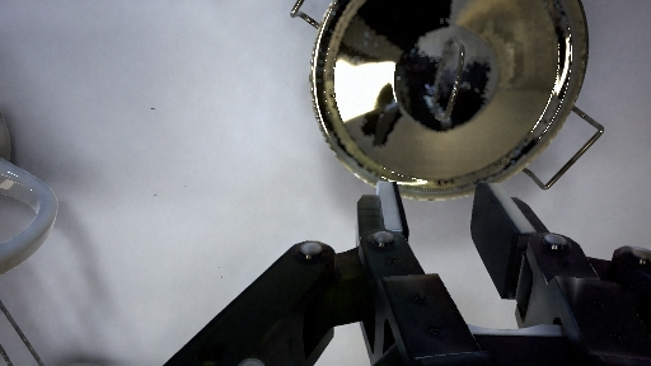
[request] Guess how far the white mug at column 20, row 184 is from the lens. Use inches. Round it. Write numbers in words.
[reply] Nine inches.
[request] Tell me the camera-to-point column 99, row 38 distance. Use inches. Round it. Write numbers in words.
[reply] Eight inches.
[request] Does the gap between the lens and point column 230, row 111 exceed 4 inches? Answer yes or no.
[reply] Yes.
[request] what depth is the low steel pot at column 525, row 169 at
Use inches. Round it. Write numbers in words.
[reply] Eight inches.
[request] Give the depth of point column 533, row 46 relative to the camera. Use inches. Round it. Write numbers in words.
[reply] Seven inches.
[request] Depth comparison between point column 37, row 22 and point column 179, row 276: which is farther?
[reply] Point column 179, row 276.
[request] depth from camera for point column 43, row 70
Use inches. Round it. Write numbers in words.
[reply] Nine inches.
